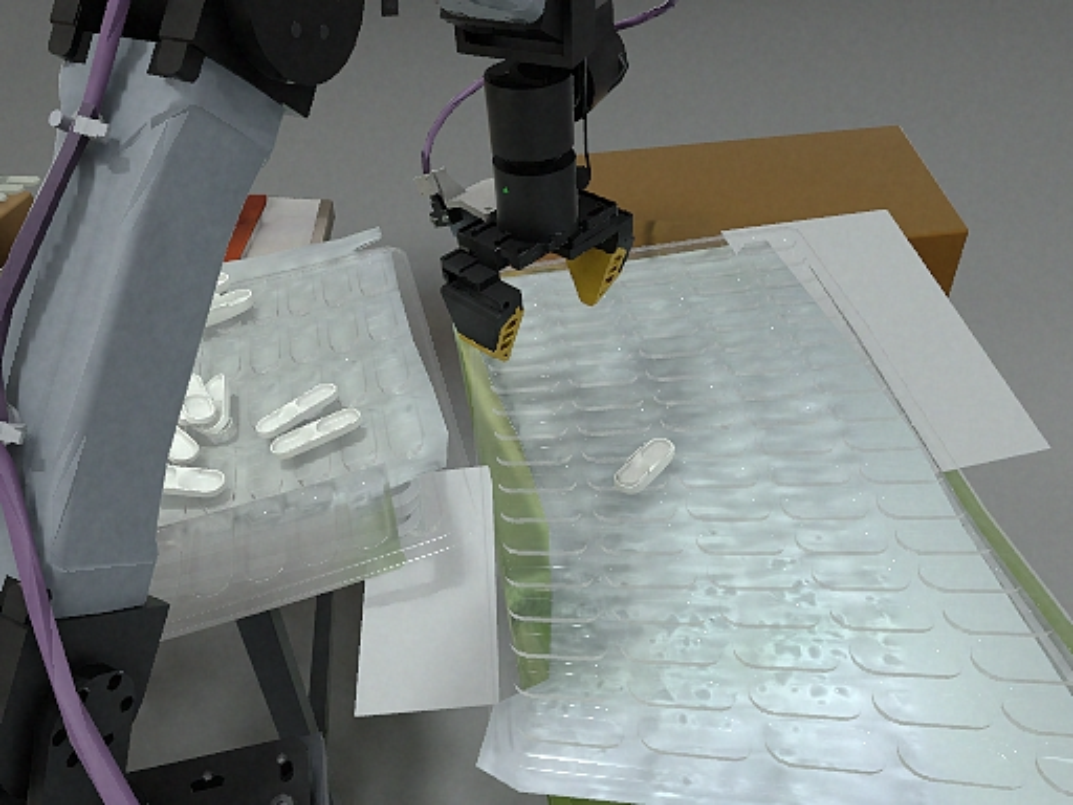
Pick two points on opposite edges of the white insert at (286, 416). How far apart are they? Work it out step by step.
Physical size ≈ 6.3 cm
Opposite edges: (258, 433), (335, 387)
Apparent size = √((335 - 258)² + (433 - 387)²) = 90 px
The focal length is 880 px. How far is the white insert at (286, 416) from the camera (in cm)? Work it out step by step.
Depth = focal length · physical size / apparent size = 880 · 6.3 / 90 = 61.6 cm
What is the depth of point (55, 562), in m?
0.293
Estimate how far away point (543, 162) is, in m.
0.582
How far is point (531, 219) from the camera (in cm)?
59.6
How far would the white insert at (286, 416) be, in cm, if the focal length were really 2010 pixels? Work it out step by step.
Depth = focal length · physical size / apparent size = 2010 · 6.3 / 90 = 140.7 cm
